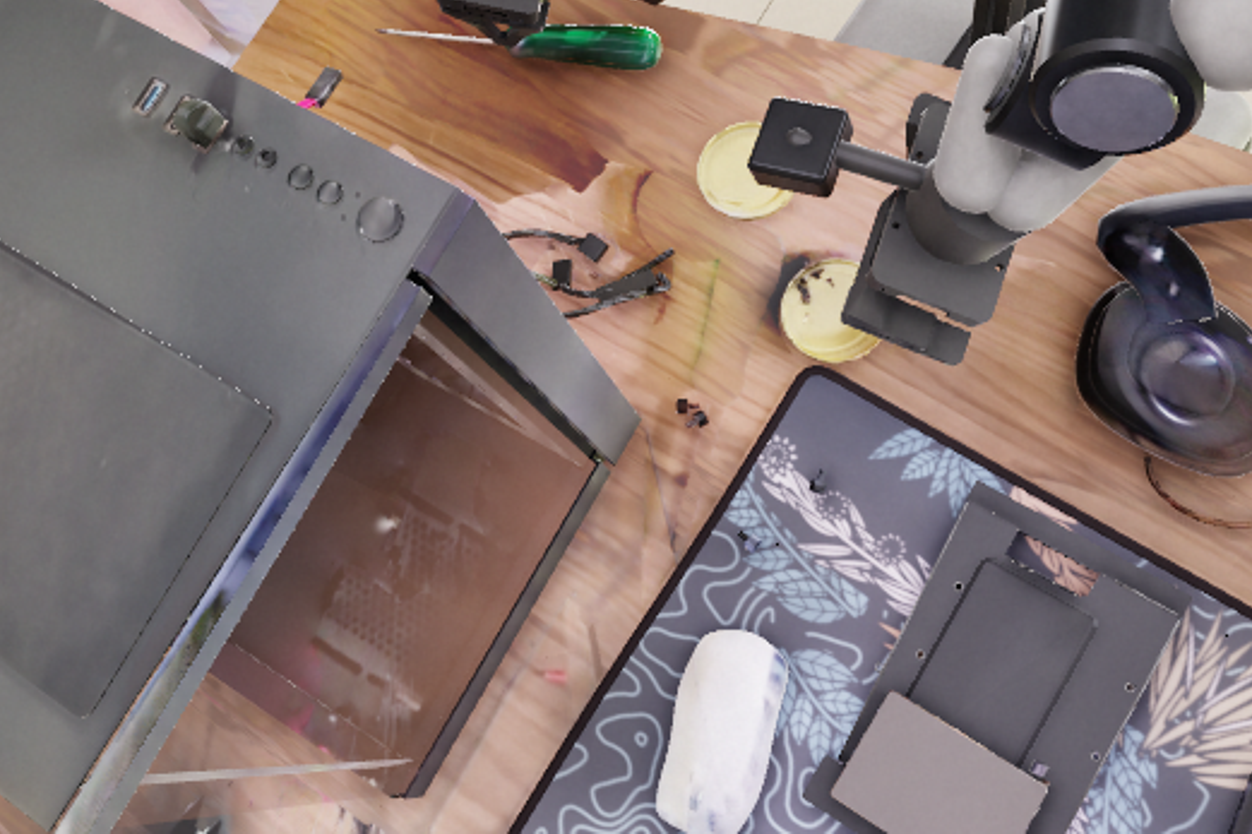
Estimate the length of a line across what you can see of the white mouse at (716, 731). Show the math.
Actual size ≈ 5.8 cm
Edges: (672, 721), (771, 745)
Apparent size = sqrt((771 - 672)^2 + (745 - 721)^2) = 102 px
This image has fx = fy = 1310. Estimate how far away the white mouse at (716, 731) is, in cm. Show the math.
Distance from the camera = focal length * actual size / apparent size = 1310 * 5.8 / 102 = 74.5 cm
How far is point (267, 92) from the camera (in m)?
0.527
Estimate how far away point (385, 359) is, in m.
0.494
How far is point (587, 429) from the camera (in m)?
0.759
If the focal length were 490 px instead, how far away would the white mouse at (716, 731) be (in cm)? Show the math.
Distance from the camera = focal length * actual size / apparent size = 490 * 5.8 / 102 = 27.9 cm
